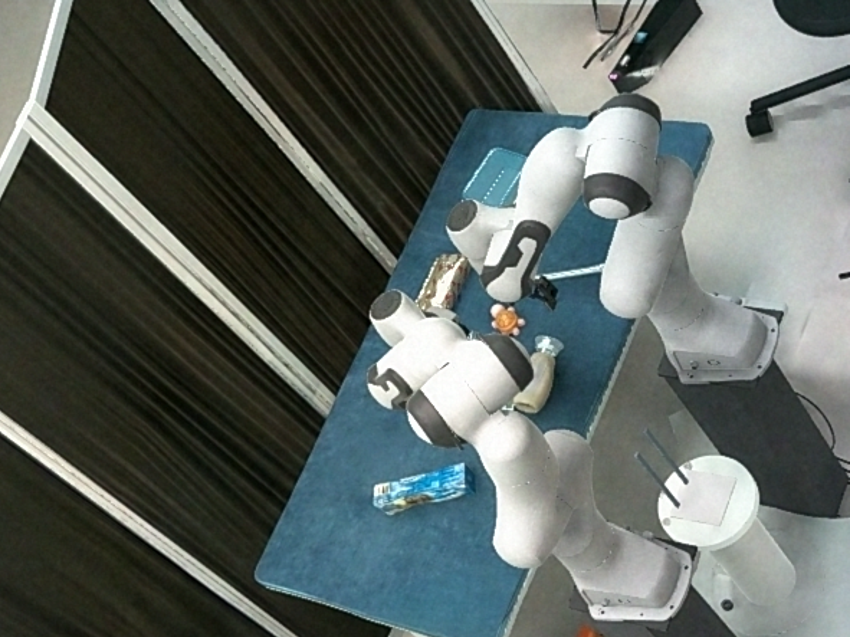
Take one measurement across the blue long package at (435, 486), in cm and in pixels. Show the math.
True span ≈ 21.1 cm
Edges: (374, 502), (474, 477)
Span in the image = sqrt((474 - 374)^2 + (502 - 477)^2) = 103 px
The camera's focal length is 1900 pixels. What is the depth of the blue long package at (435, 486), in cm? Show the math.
Depth = focal length * true span / span in the image = 1900 * 21.1 / 103 = 389.2 cm
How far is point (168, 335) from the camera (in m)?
3.790
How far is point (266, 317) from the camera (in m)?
4.042
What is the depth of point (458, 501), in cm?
380.4
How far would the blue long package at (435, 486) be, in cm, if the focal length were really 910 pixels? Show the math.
Depth = focal length * true span / span in the image = 910 * 21.1 / 103 = 186.4 cm
